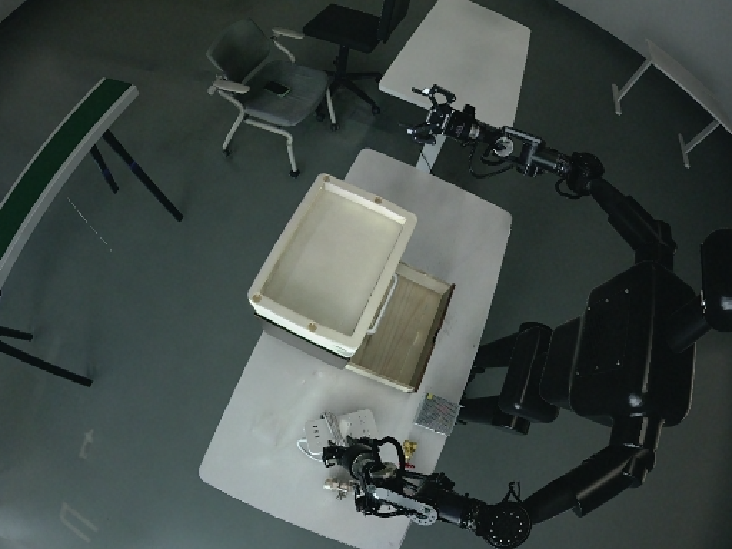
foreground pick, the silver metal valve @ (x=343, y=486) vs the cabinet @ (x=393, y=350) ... The silver metal valve.
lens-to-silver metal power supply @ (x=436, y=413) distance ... 95.3 centimetres.
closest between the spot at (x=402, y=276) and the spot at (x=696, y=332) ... The spot at (x=696, y=332).
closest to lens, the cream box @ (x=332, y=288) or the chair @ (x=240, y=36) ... The cream box.
